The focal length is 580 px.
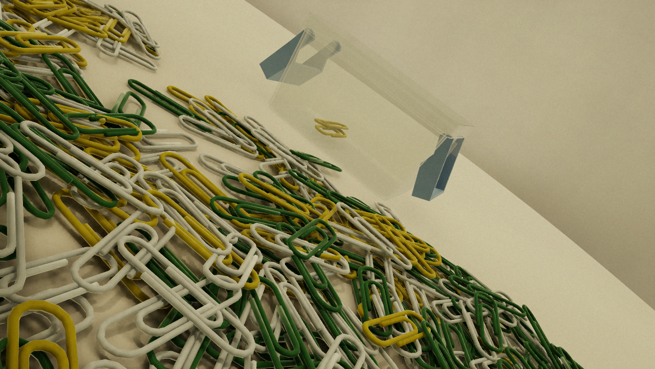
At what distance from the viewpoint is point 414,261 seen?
0.170m

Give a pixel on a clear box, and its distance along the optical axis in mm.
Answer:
(399,143), 229 mm

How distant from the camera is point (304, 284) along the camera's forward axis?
5.14 inches

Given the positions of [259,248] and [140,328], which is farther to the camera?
[259,248]

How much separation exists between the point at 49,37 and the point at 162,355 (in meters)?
0.103

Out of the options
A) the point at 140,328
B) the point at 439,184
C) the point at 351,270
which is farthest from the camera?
the point at 439,184

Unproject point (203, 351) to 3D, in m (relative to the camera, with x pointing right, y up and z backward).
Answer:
(-0.019, -0.026, -0.091)

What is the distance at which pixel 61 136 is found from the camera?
11.5 centimetres

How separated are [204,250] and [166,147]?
0.049 m

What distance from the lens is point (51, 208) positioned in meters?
0.098

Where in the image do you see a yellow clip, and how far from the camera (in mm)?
[194,223], 115 mm

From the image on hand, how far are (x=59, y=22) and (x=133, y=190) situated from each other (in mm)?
84

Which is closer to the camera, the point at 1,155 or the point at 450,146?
the point at 1,155

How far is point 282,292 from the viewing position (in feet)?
0.388

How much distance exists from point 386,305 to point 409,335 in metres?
0.011

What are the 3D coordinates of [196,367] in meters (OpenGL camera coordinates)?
(-0.020, -0.027, -0.087)

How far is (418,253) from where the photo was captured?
179mm

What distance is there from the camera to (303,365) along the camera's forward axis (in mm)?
101

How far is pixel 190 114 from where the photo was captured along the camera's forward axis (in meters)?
0.182
